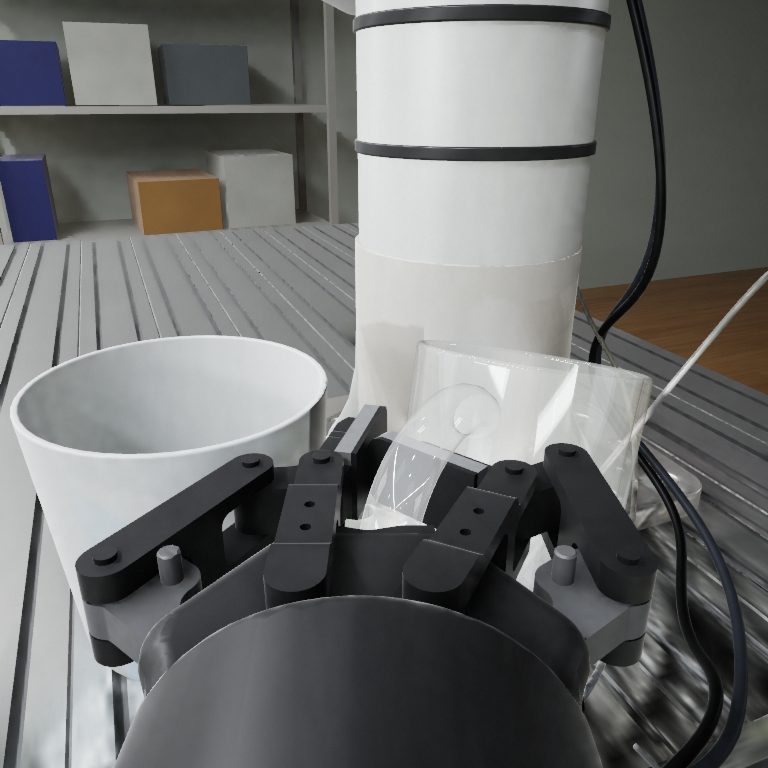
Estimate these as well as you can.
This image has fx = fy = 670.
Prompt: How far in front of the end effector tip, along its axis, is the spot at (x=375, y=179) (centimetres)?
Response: 17.2 centimeters

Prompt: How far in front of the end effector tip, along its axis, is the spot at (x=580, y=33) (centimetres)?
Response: 15.8 centimeters

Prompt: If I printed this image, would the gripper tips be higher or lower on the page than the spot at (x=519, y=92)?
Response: Lower

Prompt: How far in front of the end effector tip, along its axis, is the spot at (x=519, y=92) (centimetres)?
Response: 14.4 centimeters

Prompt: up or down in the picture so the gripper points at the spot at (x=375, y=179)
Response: Up

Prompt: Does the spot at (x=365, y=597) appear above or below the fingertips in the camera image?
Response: Below

